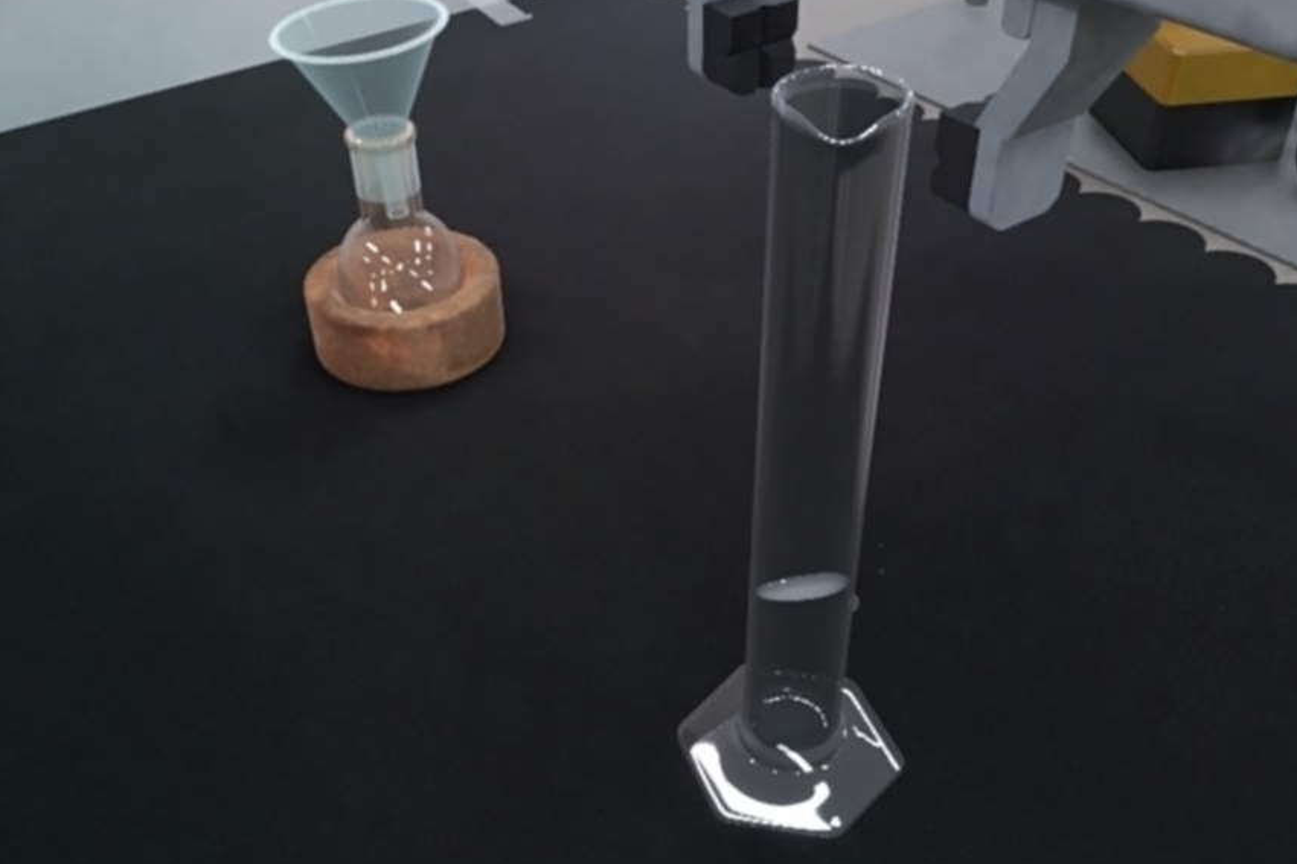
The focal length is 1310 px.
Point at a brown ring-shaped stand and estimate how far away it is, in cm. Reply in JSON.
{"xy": [464, 348], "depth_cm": 51.6}
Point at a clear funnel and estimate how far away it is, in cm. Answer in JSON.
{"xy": [336, 35], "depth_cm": 48.8}
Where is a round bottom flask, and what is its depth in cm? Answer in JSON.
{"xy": [374, 259], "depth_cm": 50.3}
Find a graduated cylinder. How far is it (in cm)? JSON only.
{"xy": [796, 777], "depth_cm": 35.8}
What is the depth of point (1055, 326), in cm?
54.0
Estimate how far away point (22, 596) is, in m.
0.436
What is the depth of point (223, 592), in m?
0.435
